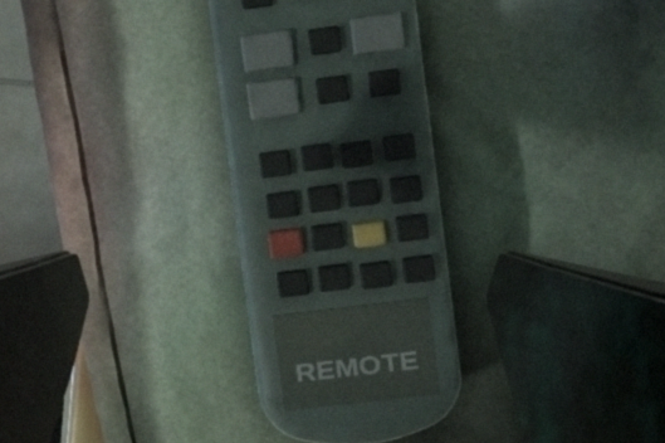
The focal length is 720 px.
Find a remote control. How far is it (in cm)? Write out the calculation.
Location: (368, 139)
Edges: (224, 124), (427, 99)
Size in the image = √((427 − 224)² + (124 − 99)²) = 205 px
True size ≈ 4.4 cm
Distance from the camera = focal length × true size / size in the image = 720 × 4.4 / 205 = 15.5 cm
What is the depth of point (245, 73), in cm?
15.6
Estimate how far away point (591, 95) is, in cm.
17.3
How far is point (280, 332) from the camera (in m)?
0.157
